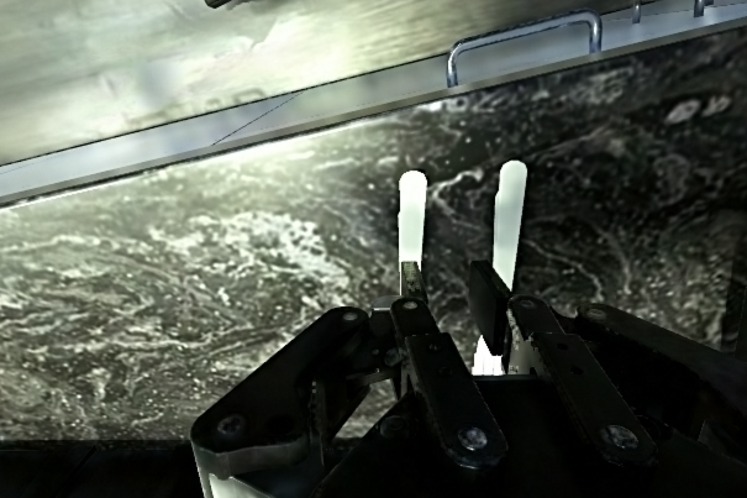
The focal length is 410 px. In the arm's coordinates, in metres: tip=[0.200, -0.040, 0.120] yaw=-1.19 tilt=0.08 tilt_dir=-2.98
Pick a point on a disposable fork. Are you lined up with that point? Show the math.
Disposable fork: pixel (505, 218)
Going straight down, the gripper lands at: (429, 237)
Error right in the image ≈ 0.035 m
Error up in the image ≈ 0.013 m
Image right, in the arm's axes = (cos(yaw), sin(yaw)) = (cos(-1.19), sin(-1.19)) = (0.372, -0.928)
Image up, in the arm's axes = (-sin(yaw), cos(yaw)) = (0.928, 0.372)
Move = error right × image right + error up × image up = 0.035 × (0.372, -0.928) + 0.013 × (0.928, 0.372) = (0.025, -0.028) m
Target = tip + move = (0.200, -0.040) + (0.025, -0.028) = (0.225, -0.068) m
Distance to move = √(0.025² + (-0.028)²) = 0.038 m
Lined up (within 0.02 m)? 0.038 ≥ 0.02, so no
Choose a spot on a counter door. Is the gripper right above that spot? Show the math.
Counter door: pixel (413, 203)
Going straight down, the gripper lands at: (429, 237)
Error right in the image ≈ -0.010 m
Error up in the image ≈ 0.020 m
Image right, in the arm's axes = (cos(yaw), sin(yaw)) = (cos(-1.19), sin(-1.19)) = (0.372, -0.928)
Image up, in the arm's axes = (-sin(yaw), cos(yaw)) = (0.928, 0.372)
Move = error right × image right + error up × image up = -0.010 × (0.372, -0.928) + 0.020 × (0.928, 0.372) = (0.015, 0.017) m
Target = tip + move = (0.200, -0.040) + (0.015, 0.017) = (0.215, -0.023) m
Distance to move = √(0.015² + 0.017²) = 0.023 m
Lined up (within 0.02 m)? 0.023 ≥ 0.02, so no
